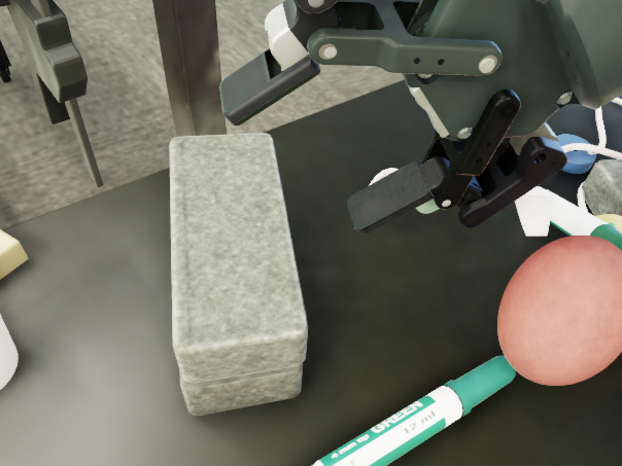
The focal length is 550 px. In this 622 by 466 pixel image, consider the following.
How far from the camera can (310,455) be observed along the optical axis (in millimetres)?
256

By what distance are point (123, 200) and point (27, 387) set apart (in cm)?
12.2

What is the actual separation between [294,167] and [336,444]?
191 mm

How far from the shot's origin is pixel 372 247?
338mm

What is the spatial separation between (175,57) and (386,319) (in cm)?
36.4

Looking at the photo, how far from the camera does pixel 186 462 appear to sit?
0.834 ft

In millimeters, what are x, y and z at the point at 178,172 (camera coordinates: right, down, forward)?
(-63, -30, 284)

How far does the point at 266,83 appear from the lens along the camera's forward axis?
195 mm

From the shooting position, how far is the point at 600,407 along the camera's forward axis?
27.2 centimetres

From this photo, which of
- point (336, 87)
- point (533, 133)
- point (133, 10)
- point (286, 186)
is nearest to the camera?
point (533, 133)

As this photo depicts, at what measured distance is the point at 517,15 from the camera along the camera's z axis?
184 millimetres

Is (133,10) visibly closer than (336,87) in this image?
No

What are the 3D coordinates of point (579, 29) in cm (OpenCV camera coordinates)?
(8.7, -6.6, 16.6)

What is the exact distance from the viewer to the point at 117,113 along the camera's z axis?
1.539 m

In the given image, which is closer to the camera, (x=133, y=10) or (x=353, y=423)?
(x=353, y=423)

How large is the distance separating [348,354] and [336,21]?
6.84 inches

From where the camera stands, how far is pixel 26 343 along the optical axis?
291mm
